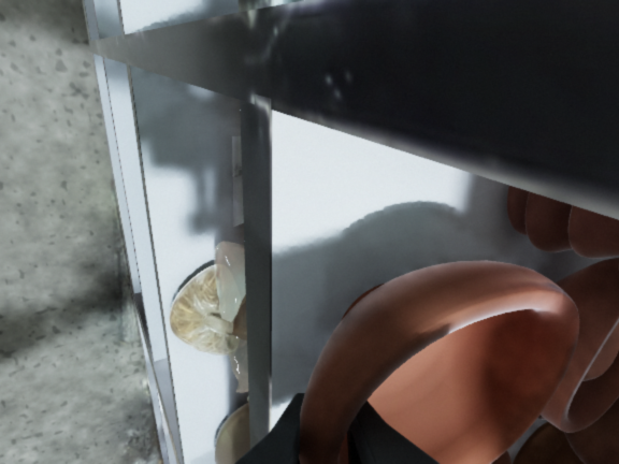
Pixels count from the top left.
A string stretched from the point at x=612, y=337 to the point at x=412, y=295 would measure 20 cm.
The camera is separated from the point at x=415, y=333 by 9 cm.
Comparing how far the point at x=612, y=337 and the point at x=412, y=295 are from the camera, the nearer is the point at x=412, y=295.
